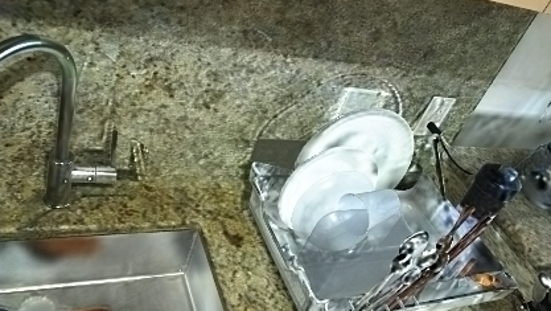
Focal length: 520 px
how far is it the spot at (381, 175) to the spot at (264, 121)
[cm] A rough figure will do.
Answer:
27 centimetres
Tell me the distance from the viewpoint to the spot at (350, 66). [cm] A rough figure will do.
Answer:
107 centimetres
How much is the distance from the spot at (546, 60) to the spot at (523, 170)? [cm] A rough figure will do.
Answer:
28 centimetres
depth check: the spot at (381, 175) vs the spot at (546, 60), which is farther
Answer:
The spot at (546, 60)
Between the spot at (313, 52) and the spot at (523, 170), which is further from where the shot was taken?
Answer:
The spot at (523, 170)
I need the actual distance from the spot at (313, 52) to the spot at (208, 226), not the on-screen one. [cm] A rough figure will do.
Answer:
40 centimetres
